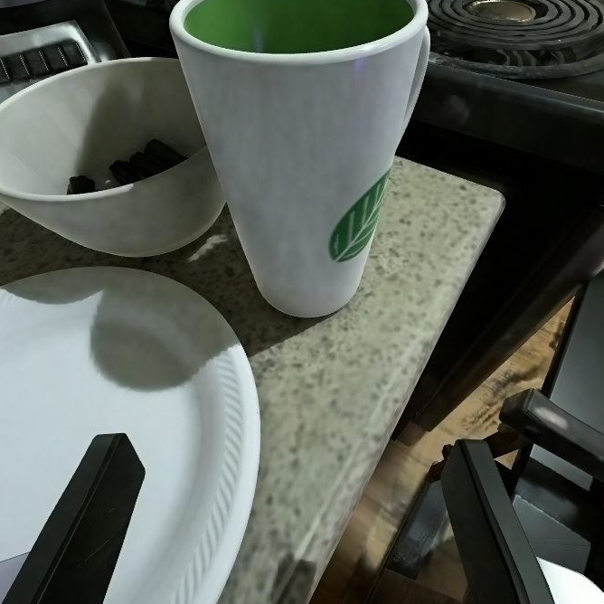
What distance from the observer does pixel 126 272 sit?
21.7cm

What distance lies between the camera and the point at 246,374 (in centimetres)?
17.8

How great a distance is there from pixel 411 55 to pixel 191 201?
0.449 feet

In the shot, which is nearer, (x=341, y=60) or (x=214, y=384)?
(x=341, y=60)

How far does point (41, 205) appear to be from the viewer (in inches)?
6.71

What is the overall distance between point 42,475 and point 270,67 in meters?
0.205

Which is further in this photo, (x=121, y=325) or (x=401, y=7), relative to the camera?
(x=121, y=325)

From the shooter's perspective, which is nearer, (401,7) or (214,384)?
(401,7)

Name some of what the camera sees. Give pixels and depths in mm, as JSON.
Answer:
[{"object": "white mug", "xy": [309, 89], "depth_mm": 97}]

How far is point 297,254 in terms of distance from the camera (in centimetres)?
16.1

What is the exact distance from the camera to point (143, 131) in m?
0.281

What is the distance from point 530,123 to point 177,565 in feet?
1.117

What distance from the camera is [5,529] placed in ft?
0.532

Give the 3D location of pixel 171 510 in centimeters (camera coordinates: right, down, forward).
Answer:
(-5.9, 9.5, 16.3)

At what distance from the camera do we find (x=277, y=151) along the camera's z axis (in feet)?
0.377

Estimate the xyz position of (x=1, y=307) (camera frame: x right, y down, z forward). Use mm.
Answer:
(-179, 3, 211)

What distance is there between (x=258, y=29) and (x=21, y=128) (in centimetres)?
18.5

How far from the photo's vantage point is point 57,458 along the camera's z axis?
0.178 metres
